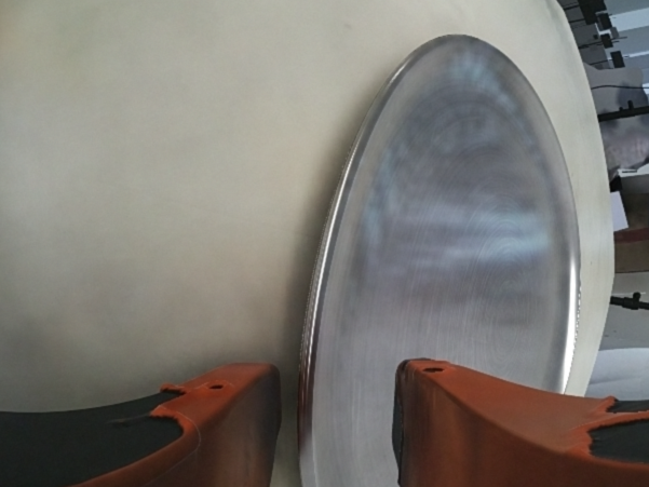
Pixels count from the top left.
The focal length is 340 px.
Q1. Checking: how far is the spot at (340, 141) from the spot at (431, 226)? I need it in mm. Number only.
A1. 43

Q2. Where along the depth axis is the spot at (93, 341), counting from the camera? I need it in mm. Number only.
A2. 48

Q3. The spot at (521, 271) or the spot at (340, 141), which one's closer?
A3. spot at (340, 141)

